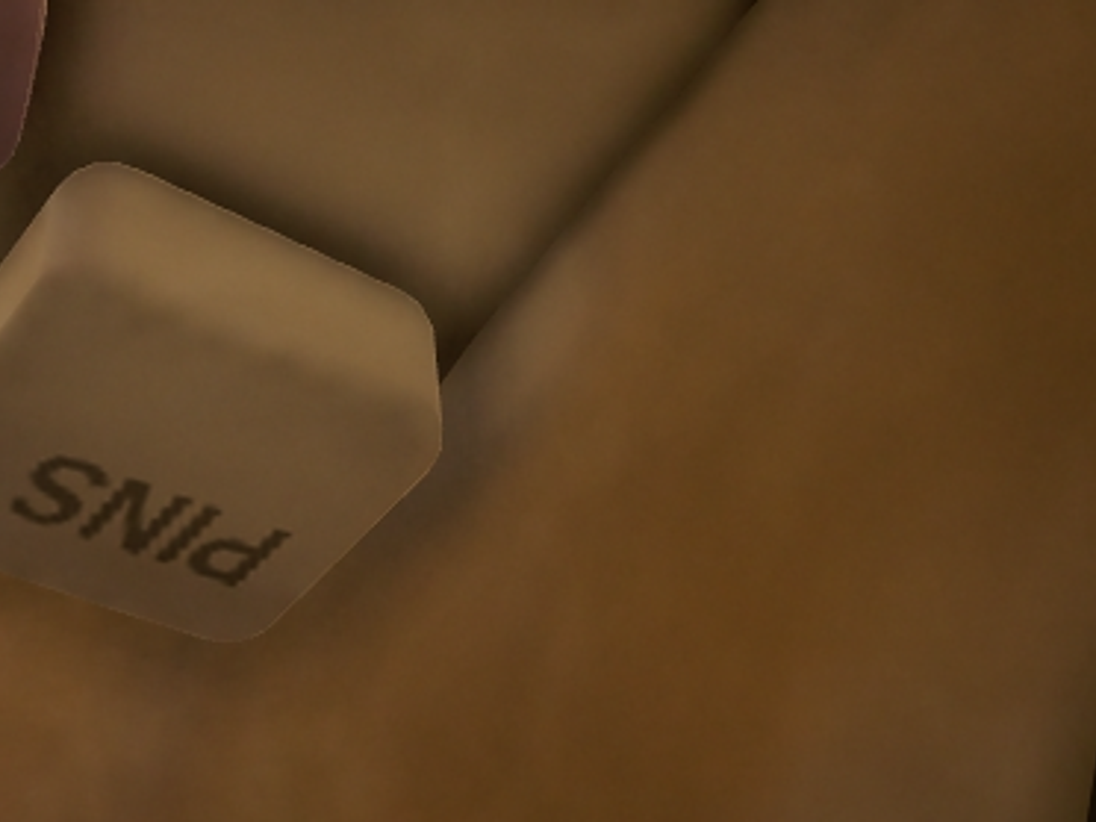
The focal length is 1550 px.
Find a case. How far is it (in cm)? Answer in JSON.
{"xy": [145, 366], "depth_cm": 13.7}
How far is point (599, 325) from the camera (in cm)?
14.8
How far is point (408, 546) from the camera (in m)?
0.163
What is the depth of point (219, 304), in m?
0.137
